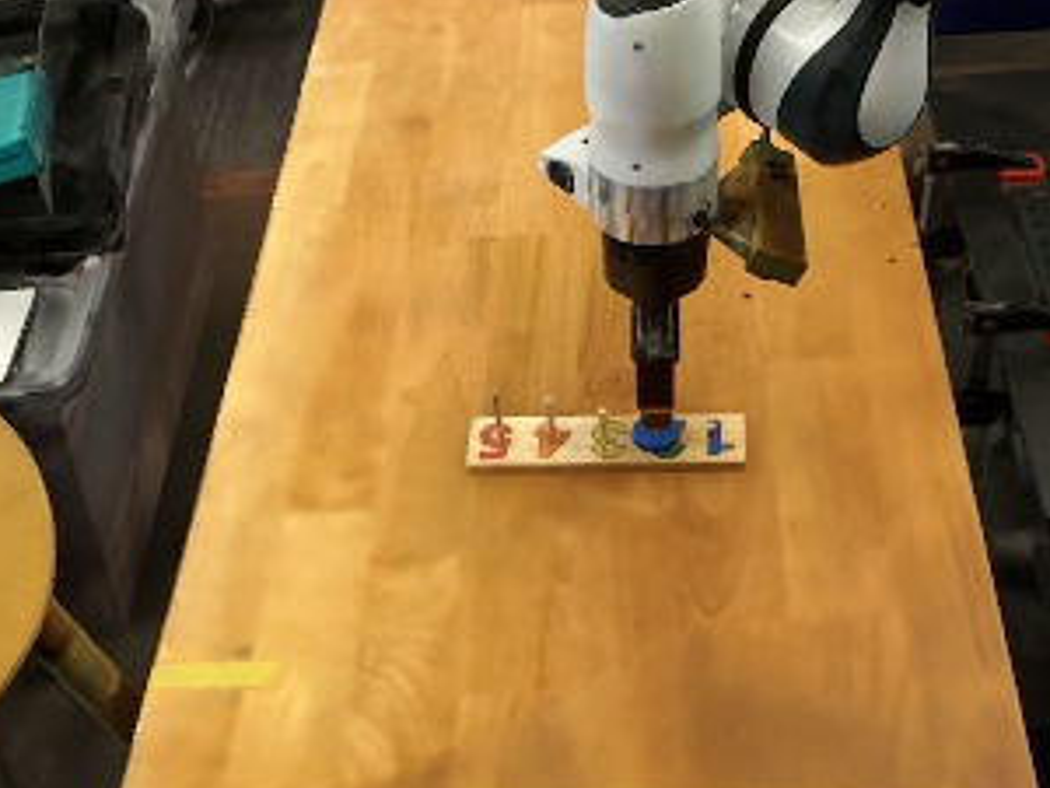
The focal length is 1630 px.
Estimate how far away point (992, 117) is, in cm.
154.2
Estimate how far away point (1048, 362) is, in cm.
129.2
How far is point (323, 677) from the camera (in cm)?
114.9
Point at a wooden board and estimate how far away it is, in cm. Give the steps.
Pixel: (544, 453)
Edges: (469, 432), (744, 432)
Apparent span = 744 - 469 = 275 px
Actual span ≈ 21.6 cm
Distance = focal length × actual span / apparent span = 1630 × 21.6 / 275 = 128.0 cm
